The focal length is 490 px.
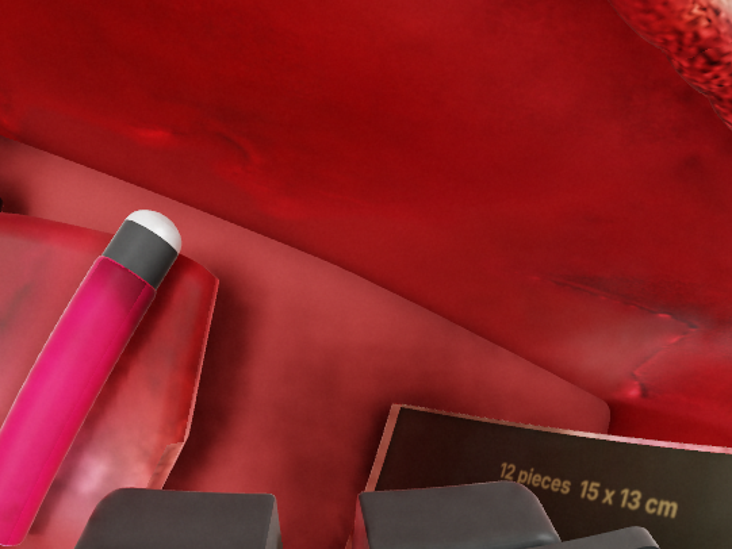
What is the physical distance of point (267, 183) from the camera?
0.445ft

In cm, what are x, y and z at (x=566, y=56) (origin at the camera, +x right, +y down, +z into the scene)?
(3.2, -3.4, 6.6)

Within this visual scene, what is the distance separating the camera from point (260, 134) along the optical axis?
0.11 metres

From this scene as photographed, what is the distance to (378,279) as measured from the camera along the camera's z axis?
0.18m

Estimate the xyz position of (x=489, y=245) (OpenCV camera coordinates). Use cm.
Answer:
(3.5, -0.8, 13.3)

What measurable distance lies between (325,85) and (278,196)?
0.186ft

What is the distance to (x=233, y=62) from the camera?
0.09 metres

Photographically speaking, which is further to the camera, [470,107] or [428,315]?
[428,315]

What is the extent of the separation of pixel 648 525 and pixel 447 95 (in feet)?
0.30

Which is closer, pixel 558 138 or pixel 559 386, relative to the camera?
pixel 558 138

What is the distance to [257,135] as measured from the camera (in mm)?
113

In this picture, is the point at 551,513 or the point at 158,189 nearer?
the point at 551,513

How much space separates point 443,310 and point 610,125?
0.404 ft

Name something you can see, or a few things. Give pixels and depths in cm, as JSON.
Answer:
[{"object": "pink stick", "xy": [87, 333], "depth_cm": 9.0}]

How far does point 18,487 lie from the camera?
0.255 ft

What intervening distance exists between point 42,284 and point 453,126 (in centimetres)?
10.2

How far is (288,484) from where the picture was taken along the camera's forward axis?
6.40 inches

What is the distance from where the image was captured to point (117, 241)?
0.10 m
